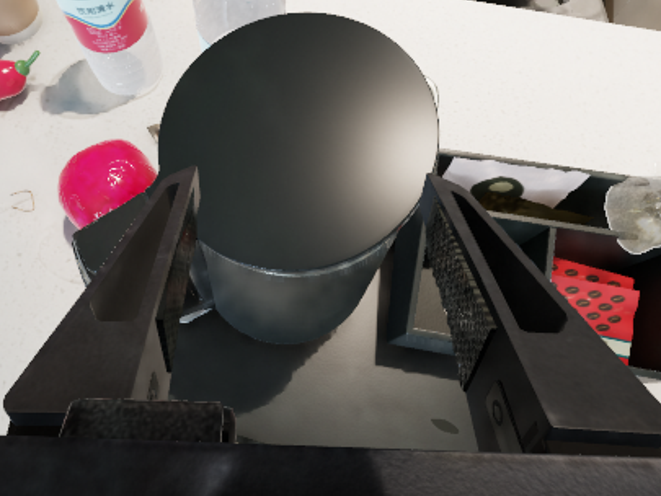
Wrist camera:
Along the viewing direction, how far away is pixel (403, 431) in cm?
35.1 cm
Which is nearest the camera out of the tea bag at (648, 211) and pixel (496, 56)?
the tea bag at (648, 211)
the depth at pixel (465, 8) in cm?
47.9 cm
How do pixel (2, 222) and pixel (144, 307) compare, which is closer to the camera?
pixel (144, 307)
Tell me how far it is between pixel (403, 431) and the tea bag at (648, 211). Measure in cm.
20.8 cm
